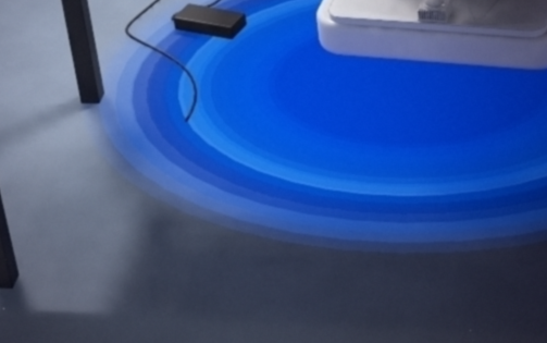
(1) Say the depth of the spot at pixel [310, 258]. (Unit: m)
Solution: 3.68m.
(2) Which is farther away in this picture, the spot at pixel [123, 313] or the black power brick at [226, 25]?
Solution: The black power brick at [226, 25].
(3) I need to know which is nearer the camera, the spot at pixel [48, 144] or the spot at pixel [435, 326].
Solution: The spot at pixel [435, 326].
(4) Is the spot at pixel [21, 14] at a shallower depth than the spot at pixel [532, 261]? Write 1 for yes and 0 for no.
Solution: 0
(5) What is the depth value of the spot at pixel [164, 272] in m?
Solution: 3.69m.
